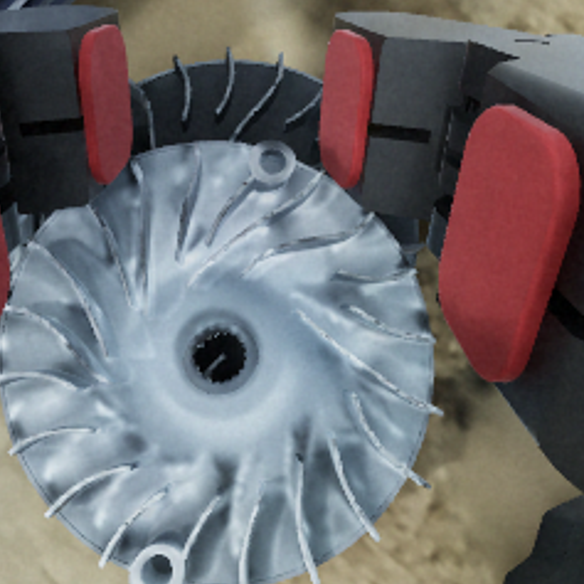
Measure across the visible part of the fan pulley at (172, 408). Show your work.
Actual size ~ 12.2 cm
Edge pixels: (45, 502), (397, 244)
Apparent size = sqrt((397 - 45)**2 + (502 - 244)**2) = 436 px
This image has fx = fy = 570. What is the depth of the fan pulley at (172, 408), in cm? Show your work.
Depth = focal length * actual size / apparent size = 570 * 12.2 / 436 = 15.9 cm
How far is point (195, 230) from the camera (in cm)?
17.2
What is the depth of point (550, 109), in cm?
6.7
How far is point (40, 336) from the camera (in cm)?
16.4
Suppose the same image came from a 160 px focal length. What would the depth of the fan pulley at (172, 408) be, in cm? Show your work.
Depth = focal length * actual size / apparent size = 160 * 12.2 / 436 = 4.5 cm
